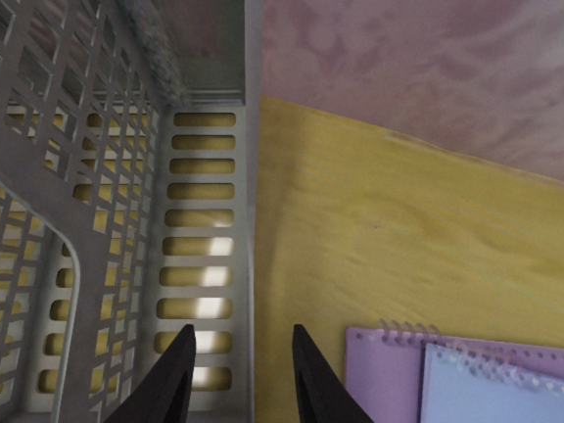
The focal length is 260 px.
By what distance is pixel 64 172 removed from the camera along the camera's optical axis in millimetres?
197

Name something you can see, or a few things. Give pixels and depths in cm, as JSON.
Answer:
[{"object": "grey file organizer", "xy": [137, 70], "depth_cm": 16.8}]

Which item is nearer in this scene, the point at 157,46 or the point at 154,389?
the point at 154,389

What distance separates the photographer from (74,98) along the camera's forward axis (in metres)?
0.205

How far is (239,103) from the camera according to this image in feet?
0.759

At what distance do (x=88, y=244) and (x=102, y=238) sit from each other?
0.039 ft

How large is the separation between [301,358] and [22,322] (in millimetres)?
216

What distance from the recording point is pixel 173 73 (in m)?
0.193

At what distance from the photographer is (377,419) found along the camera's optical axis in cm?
18.7

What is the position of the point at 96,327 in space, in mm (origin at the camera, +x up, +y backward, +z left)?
(-60, -121, 98)

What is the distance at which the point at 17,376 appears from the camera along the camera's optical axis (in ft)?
0.498

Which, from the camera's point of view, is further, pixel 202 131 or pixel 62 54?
pixel 202 131

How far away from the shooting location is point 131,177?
0.523ft

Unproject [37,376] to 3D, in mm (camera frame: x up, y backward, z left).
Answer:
(-116, -158, 174)

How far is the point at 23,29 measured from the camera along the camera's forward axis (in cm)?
7.8

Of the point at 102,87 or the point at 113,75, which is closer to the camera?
the point at 113,75

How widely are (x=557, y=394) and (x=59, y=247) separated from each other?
37.7 centimetres

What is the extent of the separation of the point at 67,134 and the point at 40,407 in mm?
208
